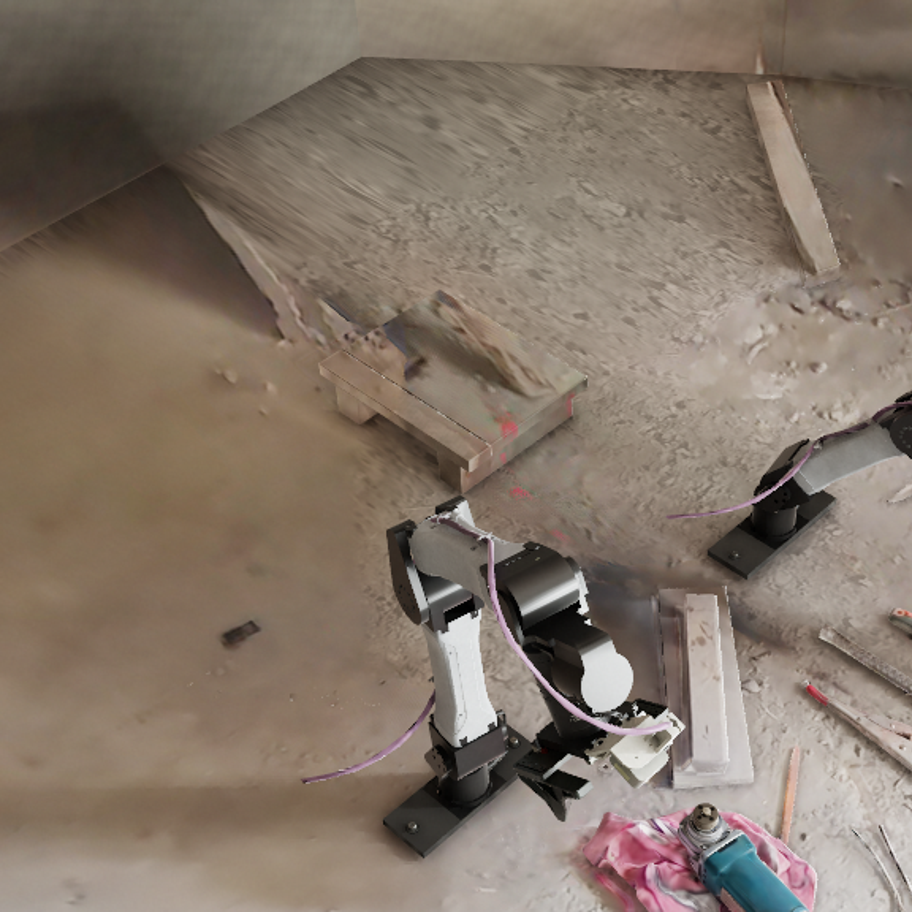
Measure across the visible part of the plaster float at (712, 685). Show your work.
Physical size: about 9.8 cm
Edge pixels: (665, 689), (739, 683)
Size in pixels = sqrt((739 - 665)^2 + (689 - 683)^2) = 74 px
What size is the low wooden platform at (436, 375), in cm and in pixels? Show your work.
Physical size: about 32.1 cm
Edge pixels: (370, 331), (534, 441)
Size in pixels = sqrt((534 - 370)^2 + (441 - 331)^2) = 197 px
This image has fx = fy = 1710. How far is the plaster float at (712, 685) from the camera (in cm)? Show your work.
Depth = focal length * physical size / size in pixels = 1710 * 9.8 / 74 = 226.5 cm
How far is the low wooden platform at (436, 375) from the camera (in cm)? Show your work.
Depth = focal length * physical size / size in pixels = 1710 * 32.1 / 197 = 278.6 cm
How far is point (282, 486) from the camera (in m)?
2.563
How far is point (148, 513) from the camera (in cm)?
252.5
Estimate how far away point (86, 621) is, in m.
2.371
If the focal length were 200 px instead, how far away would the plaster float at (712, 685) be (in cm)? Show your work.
Depth = focal length * physical size / size in pixels = 200 * 9.8 / 74 = 26.5 cm
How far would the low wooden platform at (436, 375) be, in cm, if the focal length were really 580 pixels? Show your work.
Depth = focal length * physical size / size in pixels = 580 * 32.1 / 197 = 94.5 cm
